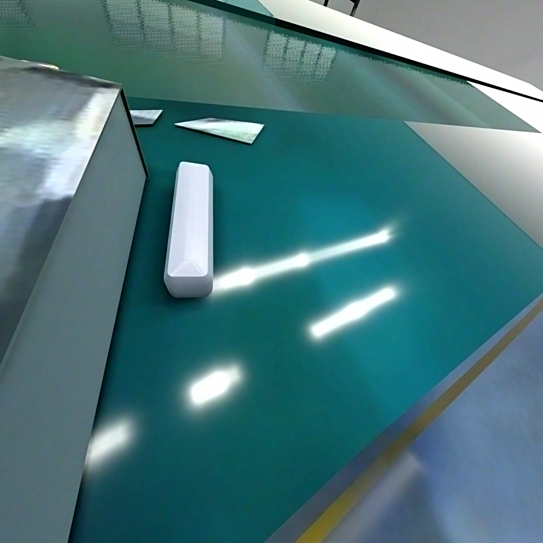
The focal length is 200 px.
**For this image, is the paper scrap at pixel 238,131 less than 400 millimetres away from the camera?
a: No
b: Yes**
b

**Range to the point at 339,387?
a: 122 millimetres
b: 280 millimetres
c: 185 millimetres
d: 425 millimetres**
a

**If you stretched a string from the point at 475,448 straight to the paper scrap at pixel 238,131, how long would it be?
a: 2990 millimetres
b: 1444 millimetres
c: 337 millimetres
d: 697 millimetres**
b

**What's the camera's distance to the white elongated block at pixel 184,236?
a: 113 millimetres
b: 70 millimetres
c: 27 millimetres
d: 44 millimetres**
a

